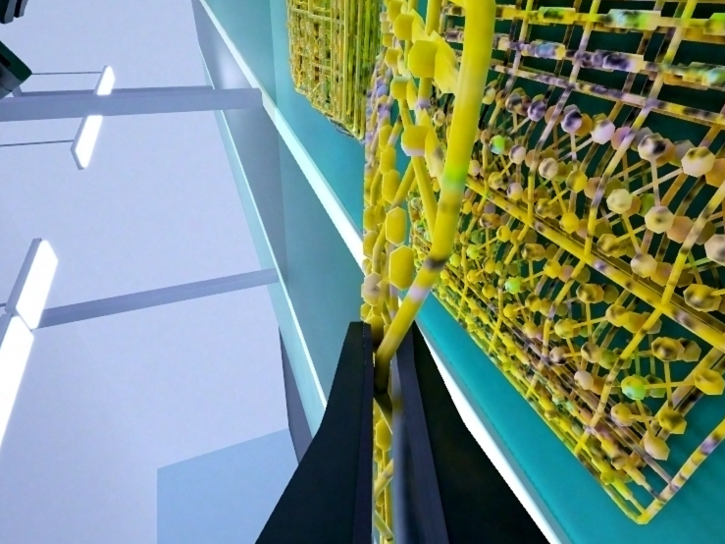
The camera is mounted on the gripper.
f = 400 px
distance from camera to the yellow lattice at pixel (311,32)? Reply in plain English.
The depth at the yellow lattice at pixel (311,32) is 35.1 centimetres.

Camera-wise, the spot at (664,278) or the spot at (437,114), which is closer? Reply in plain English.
For the spot at (664,278) versus the spot at (437,114), closer to the camera is the spot at (664,278).

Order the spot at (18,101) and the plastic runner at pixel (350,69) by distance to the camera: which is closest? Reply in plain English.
Out of the spot at (18,101) and the plastic runner at pixel (350,69), closest to the camera is the plastic runner at pixel (350,69).

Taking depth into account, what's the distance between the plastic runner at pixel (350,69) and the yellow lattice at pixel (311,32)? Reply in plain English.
The yellow lattice at pixel (311,32) lies at a distance from the plastic runner at pixel (350,69) of about 6.4 centimetres.

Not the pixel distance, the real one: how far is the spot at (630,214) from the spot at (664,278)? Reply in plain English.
Going straight from the spot at (630,214) to the spot at (664,278) covers 2.7 centimetres.

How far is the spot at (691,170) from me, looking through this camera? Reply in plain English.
In this image, the depth of the spot at (691,170) is roughly 12.8 centimetres.

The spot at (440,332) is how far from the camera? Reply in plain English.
The depth of the spot at (440,332) is 35.7 centimetres.

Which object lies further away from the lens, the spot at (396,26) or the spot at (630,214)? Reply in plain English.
Measured from the camera, the farther of the spot at (396,26) and the spot at (630,214) is the spot at (630,214).

